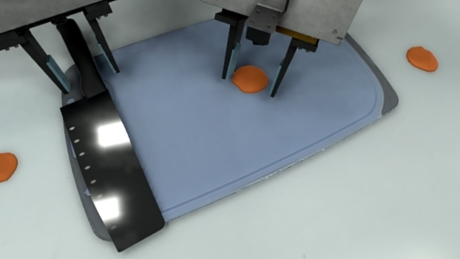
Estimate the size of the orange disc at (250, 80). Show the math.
Physical size ≈ 4.4 cm
Endpoints: (238, 68), (261, 90)
Size in pixels = √((261 - 238)² + (90 - 68)²) = 32 px
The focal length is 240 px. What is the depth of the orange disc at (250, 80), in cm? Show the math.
Distance from the camera = focal length · physical size / size in pixels = 240 · 4.4 / 32 = 33.0 cm
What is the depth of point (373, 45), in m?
0.367
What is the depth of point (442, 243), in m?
0.244
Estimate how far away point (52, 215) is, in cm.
24.2
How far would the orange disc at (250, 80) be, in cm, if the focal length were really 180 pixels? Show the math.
Distance from the camera = focal length · physical size / size in pixels = 180 · 4.4 / 32 = 24.8 cm
